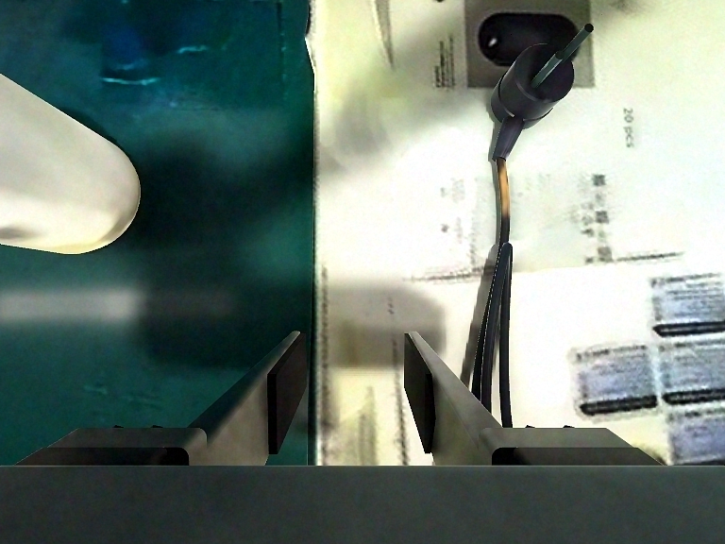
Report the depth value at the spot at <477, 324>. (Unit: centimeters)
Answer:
approximately 18 cm
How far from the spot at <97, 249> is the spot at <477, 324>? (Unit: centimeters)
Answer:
approximately 24 cm
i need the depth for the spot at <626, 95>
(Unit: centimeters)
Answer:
approximately 20 cm
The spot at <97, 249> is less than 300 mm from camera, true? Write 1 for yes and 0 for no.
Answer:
1
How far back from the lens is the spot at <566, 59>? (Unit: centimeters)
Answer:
approximately 16 cm
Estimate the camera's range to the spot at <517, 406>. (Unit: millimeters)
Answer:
approximately 180 mm
